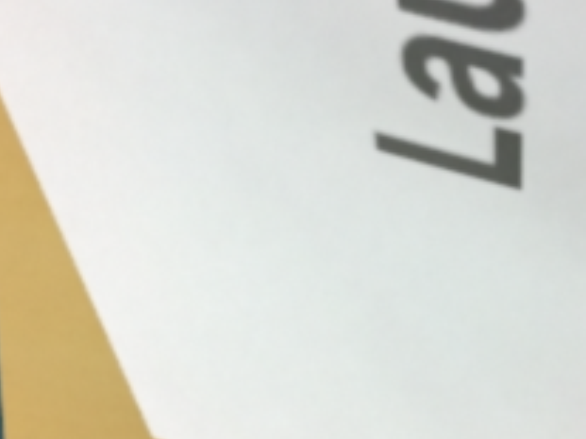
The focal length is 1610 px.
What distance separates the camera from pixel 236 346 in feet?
0.48

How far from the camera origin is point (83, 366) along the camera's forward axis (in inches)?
28.87

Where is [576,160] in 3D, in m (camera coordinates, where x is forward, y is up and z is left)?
(0.099, 0.004, -0.018)

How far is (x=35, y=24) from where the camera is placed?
0.11 metres

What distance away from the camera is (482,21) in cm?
9.2

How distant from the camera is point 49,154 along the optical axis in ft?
0.42

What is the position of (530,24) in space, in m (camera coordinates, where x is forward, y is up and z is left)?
(0.090, 0.011, -0.013)

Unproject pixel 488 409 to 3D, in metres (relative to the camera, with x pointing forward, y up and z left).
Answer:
(0.134, -0.016, -0.016)

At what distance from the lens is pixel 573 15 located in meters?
0.09

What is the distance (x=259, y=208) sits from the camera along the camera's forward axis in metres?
0.12

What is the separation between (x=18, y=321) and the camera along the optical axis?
2.452 ft

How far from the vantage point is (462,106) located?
9.9 centimetres
